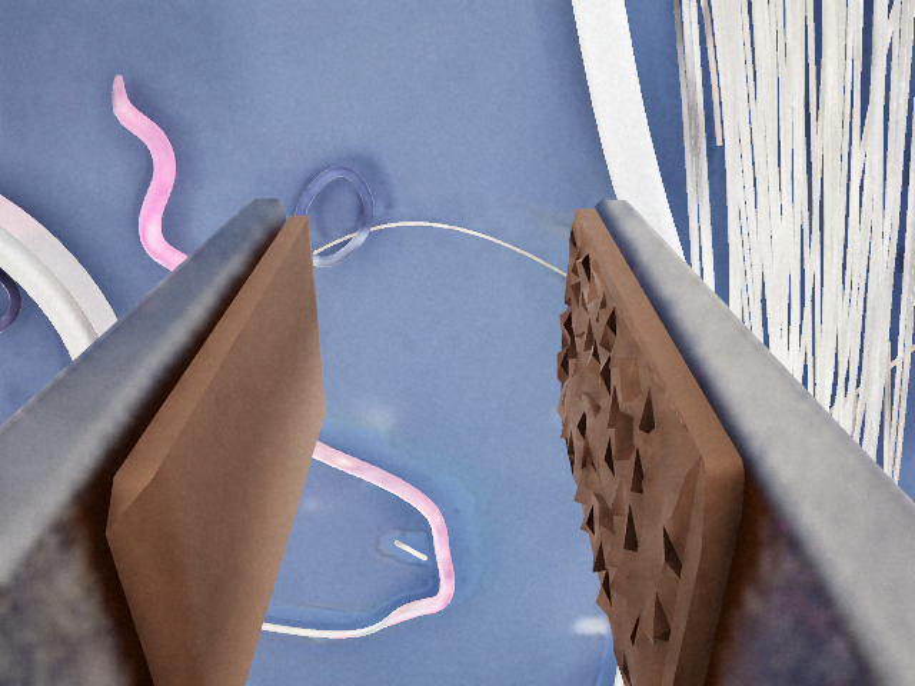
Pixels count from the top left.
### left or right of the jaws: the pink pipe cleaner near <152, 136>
left

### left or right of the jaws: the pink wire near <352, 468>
left

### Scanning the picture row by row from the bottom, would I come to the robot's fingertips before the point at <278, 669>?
no

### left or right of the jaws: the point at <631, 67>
right

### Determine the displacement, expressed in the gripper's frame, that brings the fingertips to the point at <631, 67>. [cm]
right 3.3 / up 2.0 / forward 6.6

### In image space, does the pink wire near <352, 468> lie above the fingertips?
no

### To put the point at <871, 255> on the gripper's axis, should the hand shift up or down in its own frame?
down

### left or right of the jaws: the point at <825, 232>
right

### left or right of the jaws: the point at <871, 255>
right

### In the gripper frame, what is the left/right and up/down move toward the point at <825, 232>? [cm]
right 7.7 / down 1.3

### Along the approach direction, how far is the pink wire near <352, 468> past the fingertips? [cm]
7.1

